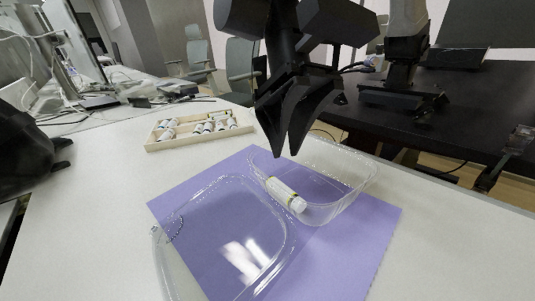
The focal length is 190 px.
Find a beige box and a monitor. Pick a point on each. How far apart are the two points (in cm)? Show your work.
Beige box: pixel (239, 117), depth ≈ 58.3 cm
Monitor: pixel (71, 39), depth ≈ 92.1 cm
Difference in the image plane ≈ 96.9 cm
Depth difference = 92.1 − 58.3 = 33.8 cm
Distance = √(difference in the image plane² + depth difference²) = √(96.9² + 33.8²) = 102.6 cm
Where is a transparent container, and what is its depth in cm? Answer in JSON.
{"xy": [209, 236], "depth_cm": 24.5}
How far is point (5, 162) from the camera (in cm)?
36.8
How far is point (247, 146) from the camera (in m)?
0.48
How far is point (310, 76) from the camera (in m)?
0.21
